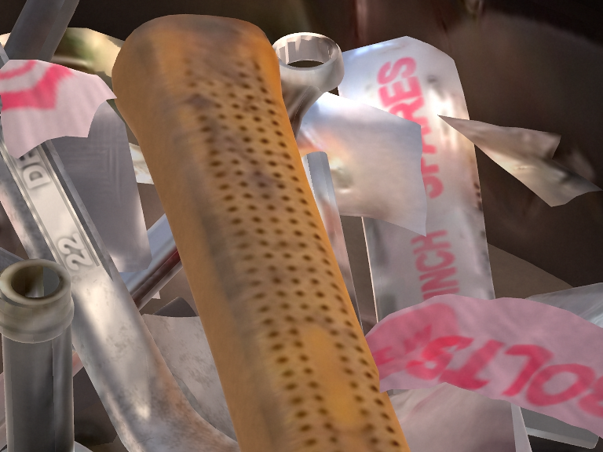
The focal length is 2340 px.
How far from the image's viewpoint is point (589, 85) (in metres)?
0.604

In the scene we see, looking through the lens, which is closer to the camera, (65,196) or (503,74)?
(65,196)

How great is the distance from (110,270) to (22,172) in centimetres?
3.0

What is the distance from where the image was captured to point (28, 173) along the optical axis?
52.7 cm

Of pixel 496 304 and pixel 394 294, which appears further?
pixel 394 294

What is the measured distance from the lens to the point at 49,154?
531 millimetres

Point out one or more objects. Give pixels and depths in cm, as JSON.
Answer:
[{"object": "orange handled hammer", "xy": [326, 378], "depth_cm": 48.9}]

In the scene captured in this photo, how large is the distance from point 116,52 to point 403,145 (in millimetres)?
87

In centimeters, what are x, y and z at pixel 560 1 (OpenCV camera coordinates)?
(6.7, -5.8, 60.4)

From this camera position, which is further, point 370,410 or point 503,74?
point 503,74

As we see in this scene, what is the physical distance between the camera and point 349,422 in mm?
479

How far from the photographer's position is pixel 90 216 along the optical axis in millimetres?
547

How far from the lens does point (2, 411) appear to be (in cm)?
53.6

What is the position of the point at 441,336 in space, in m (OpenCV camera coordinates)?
(0.030, 0.024, 0.503)

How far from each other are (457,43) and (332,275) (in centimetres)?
12.6

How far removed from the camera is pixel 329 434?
47.5 cm

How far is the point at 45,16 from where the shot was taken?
1.884ft

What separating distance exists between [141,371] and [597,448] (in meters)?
0.128
